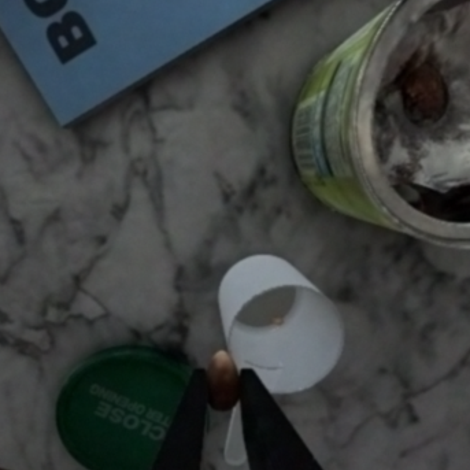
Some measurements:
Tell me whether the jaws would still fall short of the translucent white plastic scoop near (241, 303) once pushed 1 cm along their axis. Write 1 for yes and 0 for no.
1
